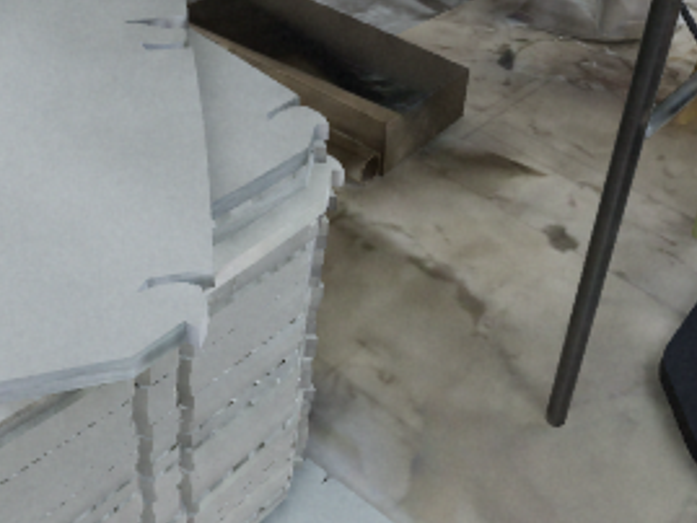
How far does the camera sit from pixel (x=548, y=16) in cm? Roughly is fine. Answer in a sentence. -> In this image, the depth of pixel (x=548, y=16) is roughly 176 centimeters.
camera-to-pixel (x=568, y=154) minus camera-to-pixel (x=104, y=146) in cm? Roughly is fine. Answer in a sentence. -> The additional distance from the camera to pixel (x=568, y=154), beyond pixel (x=104, y=146), is 80 centimeters.
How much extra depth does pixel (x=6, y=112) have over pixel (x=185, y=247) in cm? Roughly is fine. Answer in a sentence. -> The offset in depth of pixel (x=6, y=112) relative to pixel (x=185, y=247) is 9 centimeters.
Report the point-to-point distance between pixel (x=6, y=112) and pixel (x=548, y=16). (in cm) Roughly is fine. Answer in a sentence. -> The distance from pixel (x=6, y=112) to pixel (x=548, y=16) is 143 centimeters.
